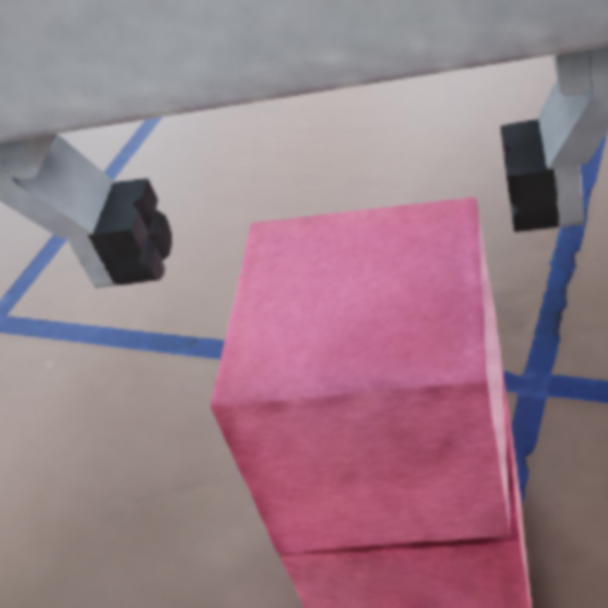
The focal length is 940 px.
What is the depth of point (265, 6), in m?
0.150
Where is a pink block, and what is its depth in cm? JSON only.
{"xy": [385, 335], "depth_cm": 19.9}
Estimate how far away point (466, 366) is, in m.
0.189
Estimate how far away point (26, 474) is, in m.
0.344
